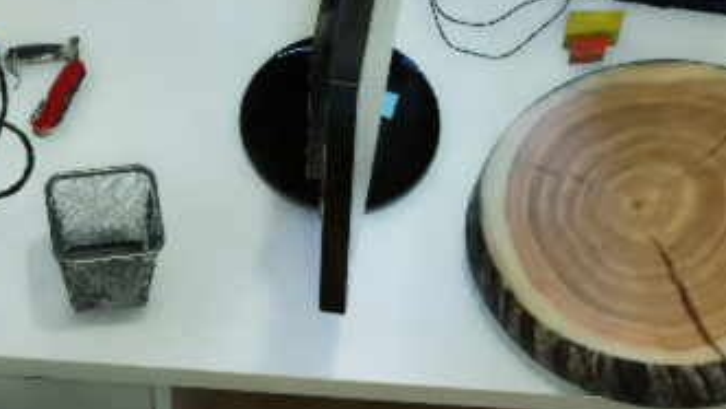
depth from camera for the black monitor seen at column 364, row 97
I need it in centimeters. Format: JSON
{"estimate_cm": 200}

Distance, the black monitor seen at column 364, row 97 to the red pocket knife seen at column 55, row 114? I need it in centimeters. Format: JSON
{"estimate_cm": 49}

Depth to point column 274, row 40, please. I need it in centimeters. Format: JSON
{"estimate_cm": 248}

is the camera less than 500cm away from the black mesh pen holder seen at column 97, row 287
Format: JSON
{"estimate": true}

